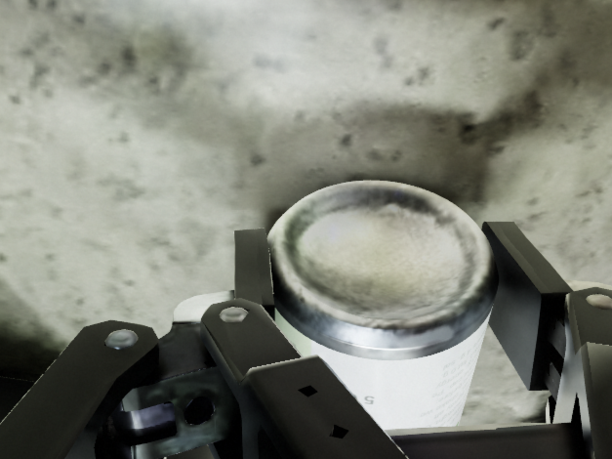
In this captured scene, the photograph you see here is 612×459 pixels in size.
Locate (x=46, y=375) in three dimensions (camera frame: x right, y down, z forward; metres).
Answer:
(-0.038, 0.022, 0.106)

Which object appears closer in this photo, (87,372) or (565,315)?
(87,372)

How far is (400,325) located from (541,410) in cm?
13.8

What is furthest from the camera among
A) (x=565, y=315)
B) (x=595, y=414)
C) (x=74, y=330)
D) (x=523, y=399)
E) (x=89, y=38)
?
(x=523, y=399)

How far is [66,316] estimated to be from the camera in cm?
20.4

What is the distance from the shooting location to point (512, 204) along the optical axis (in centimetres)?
19.0

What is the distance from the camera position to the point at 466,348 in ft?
0.50

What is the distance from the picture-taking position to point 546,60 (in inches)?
6.39

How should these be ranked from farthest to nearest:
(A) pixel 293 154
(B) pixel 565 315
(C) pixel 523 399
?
1. (C) pixel 523 399
2. (A) pixel 293 154
3. (B) pixel 565 315

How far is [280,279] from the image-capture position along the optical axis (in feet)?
0.50

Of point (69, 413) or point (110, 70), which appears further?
point (110, 70)

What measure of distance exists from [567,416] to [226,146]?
0.10m

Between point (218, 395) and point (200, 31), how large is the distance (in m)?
0.08

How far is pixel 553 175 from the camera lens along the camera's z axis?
0.18m

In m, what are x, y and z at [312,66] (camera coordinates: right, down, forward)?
(0.001, -0.036, 0.158)

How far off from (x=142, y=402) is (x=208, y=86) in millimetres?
75

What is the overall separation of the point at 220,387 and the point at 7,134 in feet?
0.28

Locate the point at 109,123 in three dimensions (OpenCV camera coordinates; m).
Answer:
(-0.045, -0.024, 0.163)

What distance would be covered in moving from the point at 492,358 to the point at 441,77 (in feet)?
0.35

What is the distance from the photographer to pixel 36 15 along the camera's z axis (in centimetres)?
14.5

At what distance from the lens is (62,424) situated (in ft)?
0.31

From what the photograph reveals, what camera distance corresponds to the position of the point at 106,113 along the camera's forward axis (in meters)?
0.16
